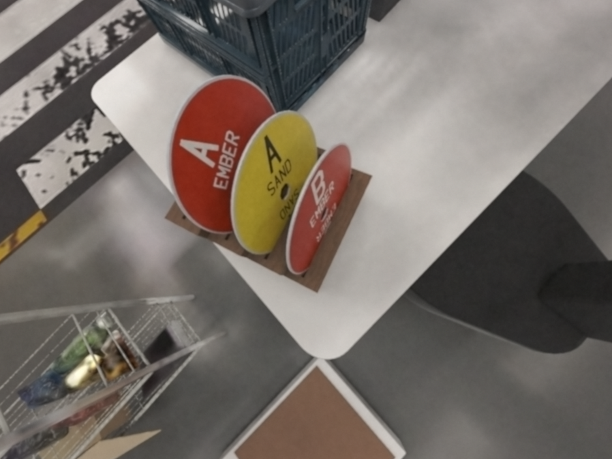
Measured from the camera, the wire rack seen at (16, 435) is 289 millimeters away.
The estimated distance from the point at (269, 194) to the point at (567, 199) is 1521 millimeters.
As the crow flies, the brown rectangular panel seen at (310, 416) to the disc seen at (256, 229) is 981 millimeters.
The distance from the camera to the brown rectangular panel seen at (310, 416) is 759 millimeters.
In the real scene, the point at (388, 133) and the wire rack seen at (16, 435) are separated by 752 millimeters, point to point.
Of the point at (567, 199) and the disc seen at (256, 229), the more remote from the camera is the point at (567, 199).
